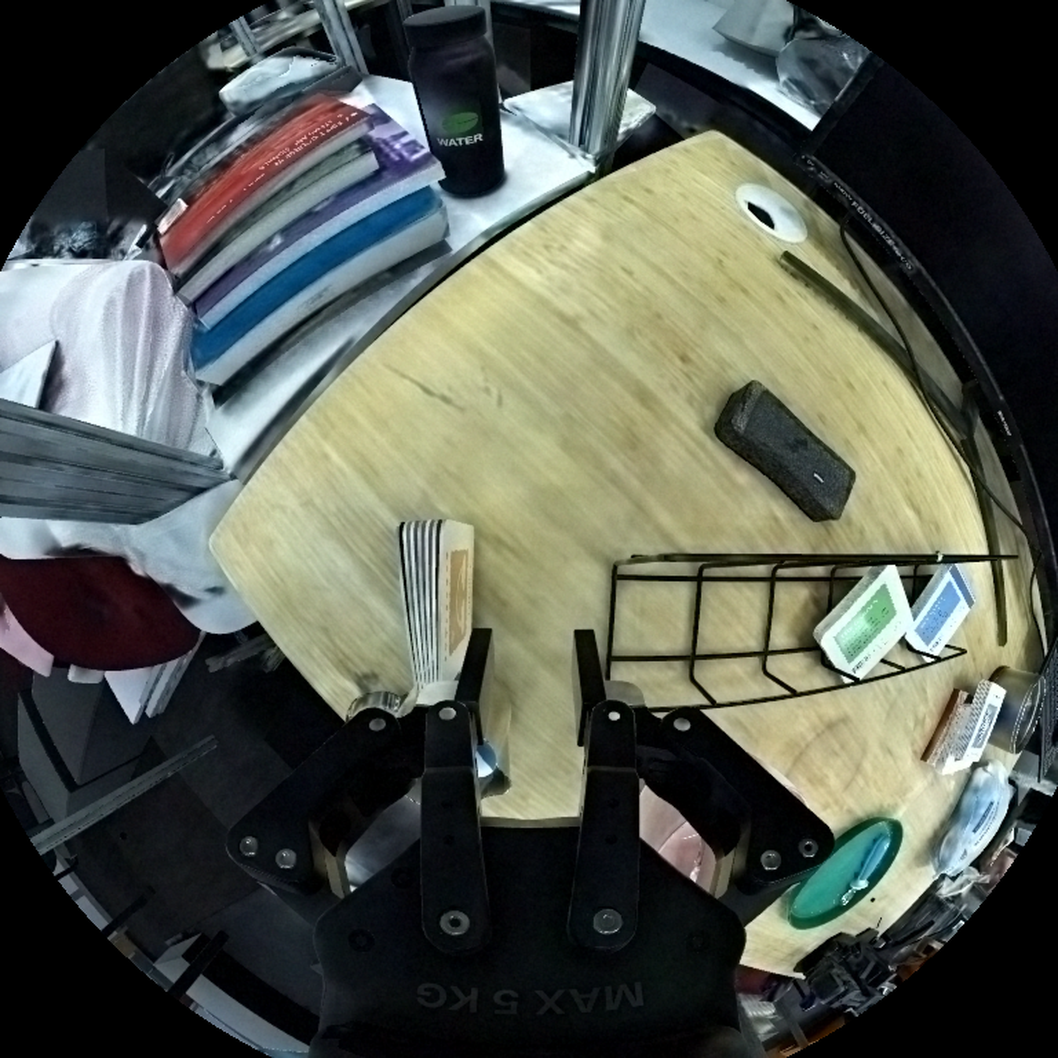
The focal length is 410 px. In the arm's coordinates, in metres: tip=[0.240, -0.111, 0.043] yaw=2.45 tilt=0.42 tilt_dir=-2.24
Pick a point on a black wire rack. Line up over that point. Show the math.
Black wire rack: pixel (777, 558)
Where the gripper would land: (532, 597)
Offset right in the picture ~ 0.121 m
Offset up in the picture ~ 0.030 m
Picture right, in the arm's axes = (cos(yaw), sin(yaw)) = (cos(2.45), sin(2.45)) = (-0.770, 0.638)
Picture up, in the arm's axes = (-sin(yaw), cos(yaw)) = (-0.638, -0.770)
Move = offset right * picture right + offset up * picture up = 0.121 * (-0.770, 0.638) + 0.030 * (-0.638, -0.770) = (-0.112, 0.054) m
New position = tip + move = (0.240, -0.111) + (-0.112, 0.054) = (0.128, -0.057) m
Length of the move = sqrt((-0.112)**2 + 0.054**2) = 0.124 m
Lined up to begin with (within 0.02 m)? 0.124 >= 0.02, so no
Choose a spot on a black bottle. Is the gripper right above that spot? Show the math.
Black bottle: pixel (449, 90)
Where the gripper would land: (532, 597)
Offset right in the picture ~ -0.070 m
Offset up in the picture ~ 0.430 m
Picture right, in the arm's axes = (cos(yaw), sin(yaw)) = (cos(2.45), sin(2.45)) = (-0.770, 0.638)
Picture up, in the arm's axes = (-sin(yaw), cos(yaw)) = (-0.638, -0.770)
Move = offset right * picture right + offset up * picture up = -0.070 * (-0.770, 0.638) + 0.430 * (-0.638, -0.770) = (-0.220, -0.376) m
New position = tip + move = (0.240, -0.111) + (-0.220, -0.376) = (0.020, -0.487) m
Length of the move = sqrt((-0.220)**2 + (-0.376)**2) = 0.436 m
Lined up (within 0.02 m)? 0.436 >= 0.02, so no
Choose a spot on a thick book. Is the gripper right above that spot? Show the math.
Thick book: pixel (312, 295)
Where the gripper would land: (532, 597)
Offset right in the picture ~ -0.207 m
Offset up in the picture ~ 0.270 m
Picture right, in the arm's axes = (cos(yaw), sin(yaw)) = (cos(2.45), sin(2.45)) = (-0.770, 0.638)
Picture up, in the arm's axes = (-sin(yaw), cos(yaw)) = (-0.638, -0.770)
Move = offset right * picture right + offset up * picture up = -0.207 * (-0.770, 0.638) + 0.270 * (-0.638, -0.770) = (-0.013, -0.340) m
New position = tip + move = (0.240, -0.111) + (-0.013, -0.340) = (0.227, -0.451) m
Length of the move = sqrt((-0.013)**2 + (-0.340)**2) = 0.340 m
Lined up (within 0.02 m)? 0.340 >= 0.02, so no
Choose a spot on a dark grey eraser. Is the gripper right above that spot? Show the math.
Dark grey eraser: pixel (752, 422)
Where the gripper would land: (532, 597)
Offset right in the picture ~ 0.161 m
Offset up in the picture ~ 0.125 m
Picture right, in the arm's axes = (cos(yaw), sin(yaw)) = (cos(2.45), sin(2.45)) = (-0.770, 0.638)
Picture up, in the arm's axes = (-sin(yaw), cos(yaw)) = (-0.638, -0.770)
Move = offset right * picture right + offset up * picture up = 0.161 * (-0.770, 0.638) + 0.125 * (-0.638, -0.770) = (-0.204, 0.006) m
New position = tip + move = (0.240, -0.111) + (-0.204, 0.006) = (0.036, -0.105) m
Length of the move = sqrt((-0.204)**2 + 0.006**2) = 0.204 m
Lined up (within 0.02 m)? 0.204 >= 0.02, so no
